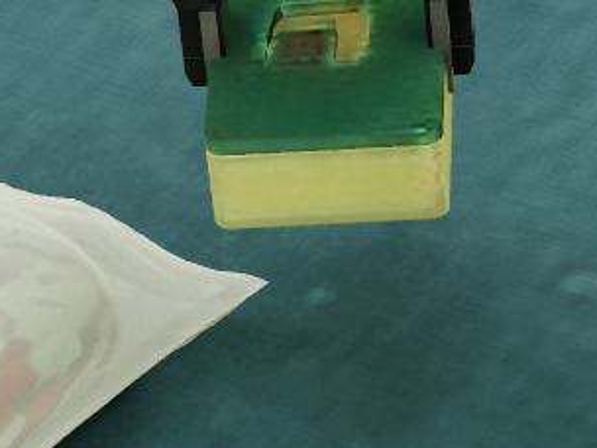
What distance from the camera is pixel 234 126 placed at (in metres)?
1.463

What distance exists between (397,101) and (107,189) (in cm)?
19.2

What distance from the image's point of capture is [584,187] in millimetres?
1611

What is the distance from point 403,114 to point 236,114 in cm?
5.0

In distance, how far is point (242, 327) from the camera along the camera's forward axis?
61.81 inches

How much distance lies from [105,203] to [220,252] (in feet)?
0.161

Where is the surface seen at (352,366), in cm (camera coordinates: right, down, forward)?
(1.7, 4.5, 155.0)

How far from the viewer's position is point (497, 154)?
5.343ft

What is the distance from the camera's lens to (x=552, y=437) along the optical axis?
4.973 feet

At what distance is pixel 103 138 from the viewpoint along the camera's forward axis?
1654 mm

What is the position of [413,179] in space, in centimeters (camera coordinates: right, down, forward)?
(3.4, -1.3, 146.4)

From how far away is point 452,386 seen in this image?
1.539 meters

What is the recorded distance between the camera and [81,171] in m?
1.640

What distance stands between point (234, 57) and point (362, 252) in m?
0.127

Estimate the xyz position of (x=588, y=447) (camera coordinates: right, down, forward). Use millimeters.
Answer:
(89, 69, 1511)

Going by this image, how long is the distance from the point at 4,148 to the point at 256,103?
0.666 feet

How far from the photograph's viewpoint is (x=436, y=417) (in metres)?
1.528
